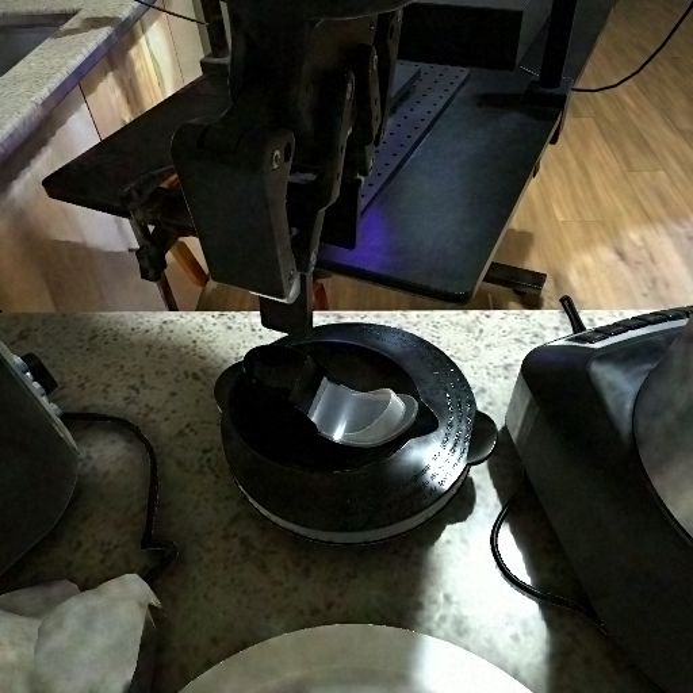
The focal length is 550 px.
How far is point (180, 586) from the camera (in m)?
0.301
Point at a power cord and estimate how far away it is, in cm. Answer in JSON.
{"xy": [550, 597], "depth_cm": 28.3}
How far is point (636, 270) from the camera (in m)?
1.689
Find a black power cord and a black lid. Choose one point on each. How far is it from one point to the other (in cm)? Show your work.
Black power cord: pixel (156, 543), depth ≈ 31.1 cm
Black lid: pixel (383, 395), depth ≈ 33.1 cm
Difference in the image plane ≈ 15.2 cm
Depth difference = 33.1 − 31.1 = 2.0 cm
Straight-line distance = √(difference in the image plane² + depth difference²) = √(15.2² + 2.0²) = 15.3 cm
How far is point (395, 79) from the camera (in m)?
0.798
